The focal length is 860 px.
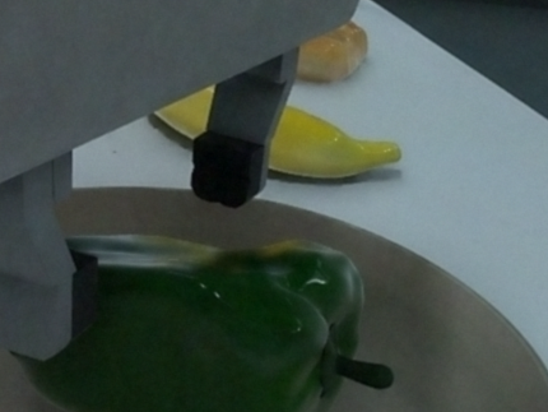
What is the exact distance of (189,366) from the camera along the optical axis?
0.194 metres

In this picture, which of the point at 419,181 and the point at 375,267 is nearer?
the point at 375,267

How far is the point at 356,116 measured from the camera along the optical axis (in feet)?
1.829

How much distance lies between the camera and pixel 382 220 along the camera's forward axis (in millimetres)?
408

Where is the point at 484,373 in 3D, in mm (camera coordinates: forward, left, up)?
(264, -67, -53)

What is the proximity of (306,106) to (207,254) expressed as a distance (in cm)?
35.7

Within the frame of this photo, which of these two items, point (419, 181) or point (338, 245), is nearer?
point (338, 245)

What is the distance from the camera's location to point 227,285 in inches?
7.32

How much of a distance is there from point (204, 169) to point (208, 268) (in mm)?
64

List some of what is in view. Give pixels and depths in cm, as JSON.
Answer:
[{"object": "green pepper", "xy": [194, 314], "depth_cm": 18.5}, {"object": "yellow banana", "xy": [331, 151], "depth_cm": 43.4}]

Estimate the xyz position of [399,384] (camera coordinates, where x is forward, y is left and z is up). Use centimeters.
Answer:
(26.9, -4.0, -5.7)

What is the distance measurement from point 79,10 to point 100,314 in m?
0.083

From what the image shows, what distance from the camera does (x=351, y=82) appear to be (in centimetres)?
63.4

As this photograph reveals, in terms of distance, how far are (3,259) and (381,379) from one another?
0.091 meters

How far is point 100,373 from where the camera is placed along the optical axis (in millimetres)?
206

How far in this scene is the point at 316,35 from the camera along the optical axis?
0.245m

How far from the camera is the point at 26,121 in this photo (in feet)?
0.416
